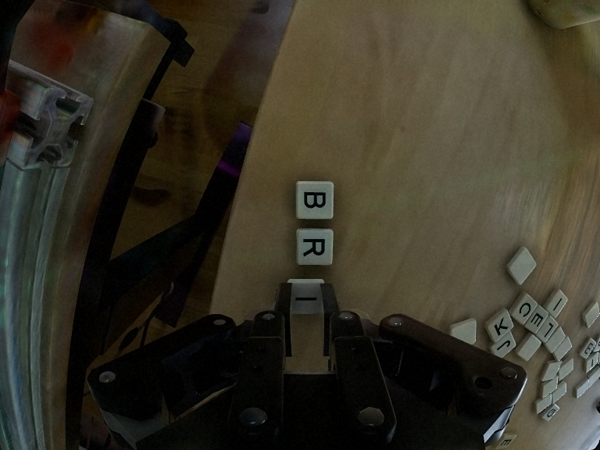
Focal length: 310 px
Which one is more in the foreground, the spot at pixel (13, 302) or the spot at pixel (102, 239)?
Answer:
the spot at pixel (13, 302)
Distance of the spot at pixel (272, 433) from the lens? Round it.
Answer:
5 centimetres
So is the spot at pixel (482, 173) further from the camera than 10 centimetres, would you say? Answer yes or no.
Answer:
yes
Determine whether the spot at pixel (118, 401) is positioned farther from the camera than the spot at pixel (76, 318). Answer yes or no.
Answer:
no
